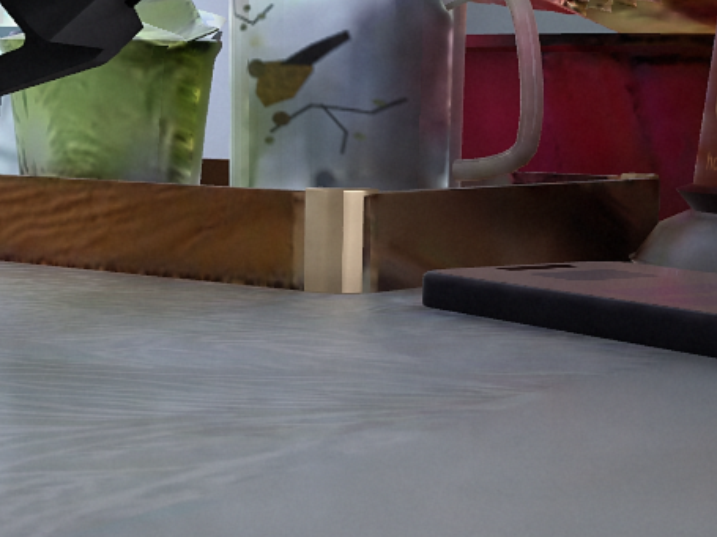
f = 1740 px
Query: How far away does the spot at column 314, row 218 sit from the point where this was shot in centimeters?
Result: 50.3 cm
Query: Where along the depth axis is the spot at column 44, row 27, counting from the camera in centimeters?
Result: 43.3 cm
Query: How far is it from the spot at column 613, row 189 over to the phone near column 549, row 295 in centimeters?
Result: 18.8 cm
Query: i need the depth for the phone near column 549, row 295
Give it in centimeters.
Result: 42.9 cm
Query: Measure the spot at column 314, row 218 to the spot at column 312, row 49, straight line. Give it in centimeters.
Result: 12.3 cm
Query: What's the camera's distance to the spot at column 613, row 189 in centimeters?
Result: 60.9 cm
